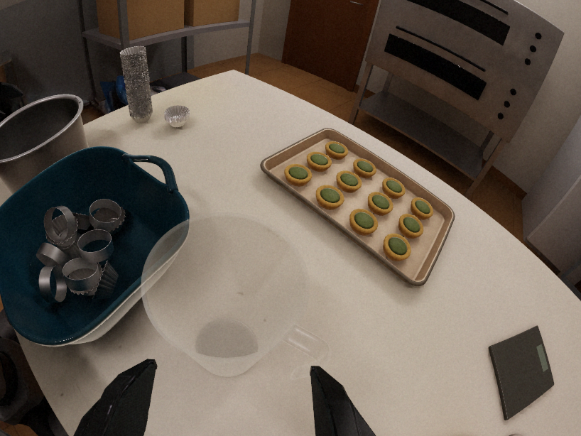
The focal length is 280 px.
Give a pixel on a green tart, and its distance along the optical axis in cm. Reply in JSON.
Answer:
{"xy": [296, 178], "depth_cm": 47.1}

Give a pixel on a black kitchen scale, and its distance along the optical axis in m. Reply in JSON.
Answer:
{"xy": [523, 382], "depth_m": 0.289}

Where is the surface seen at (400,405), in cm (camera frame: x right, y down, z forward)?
(14.1, 22.9, 27.3)

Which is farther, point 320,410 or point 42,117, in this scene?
point 42,117

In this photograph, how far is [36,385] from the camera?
0.242m

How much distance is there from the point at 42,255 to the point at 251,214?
322 mm

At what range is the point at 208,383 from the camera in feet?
0.845

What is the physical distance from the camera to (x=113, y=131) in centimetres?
50.3

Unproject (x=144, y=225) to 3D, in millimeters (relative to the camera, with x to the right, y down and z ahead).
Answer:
(-211, 12, 366)

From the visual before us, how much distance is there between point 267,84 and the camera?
2.477ft

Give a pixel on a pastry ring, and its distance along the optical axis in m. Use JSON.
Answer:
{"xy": [95, 255], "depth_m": 0.277}

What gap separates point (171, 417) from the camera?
22.2 centimetres

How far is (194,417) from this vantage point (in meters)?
0.229

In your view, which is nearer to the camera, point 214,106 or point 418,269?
point 418,269

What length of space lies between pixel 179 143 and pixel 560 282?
96.4cm

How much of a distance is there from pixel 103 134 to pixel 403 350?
26.88 inches

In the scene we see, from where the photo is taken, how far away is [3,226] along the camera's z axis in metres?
0.233

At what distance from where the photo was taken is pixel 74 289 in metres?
0.249

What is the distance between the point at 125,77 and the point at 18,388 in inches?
23.47

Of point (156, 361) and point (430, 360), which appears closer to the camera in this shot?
point (156, 361)

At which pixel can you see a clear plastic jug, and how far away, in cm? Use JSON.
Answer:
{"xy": [214, 261], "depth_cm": 22.4}
